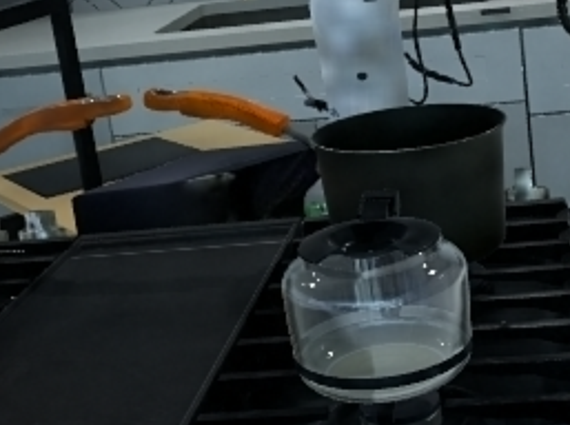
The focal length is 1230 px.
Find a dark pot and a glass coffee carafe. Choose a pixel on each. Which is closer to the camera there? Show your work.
Dark pot: at (455, 189), depth ≈ 98.7 cm
Glass coffee carafe: at (382, 335), depth ≈ 76.1 cm
Depths: 76.1 < 98.7
Closer: glass coffee carafe
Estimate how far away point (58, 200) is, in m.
2.175
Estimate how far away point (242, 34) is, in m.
2.611
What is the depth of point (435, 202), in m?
0.984
